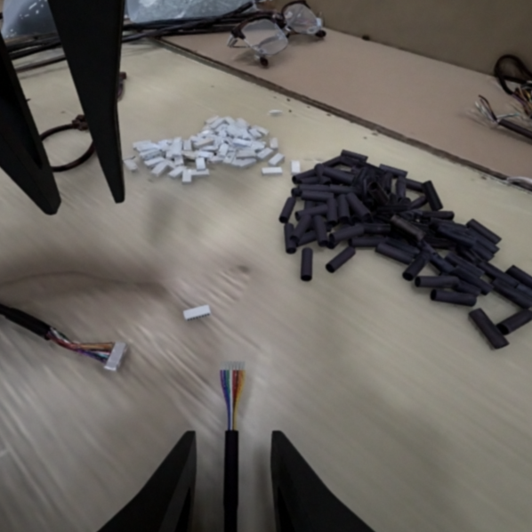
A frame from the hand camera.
the eyeglasses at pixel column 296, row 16 offset from fingertips: 74 millimeters to the right / 266 millimeters up / 348 millimeters forward.
offset to the spot at pixel column 77, row 478, gripper frame: 60 millimeters to the left / 28 millimeters down / 14 millimeters forward.
fingertips to the spot at pixel column 470, row 276: 160 millimeters.
fingertip-to-spot at pixel column 364, row 415 lateral offset: 57 millimeters to the right.
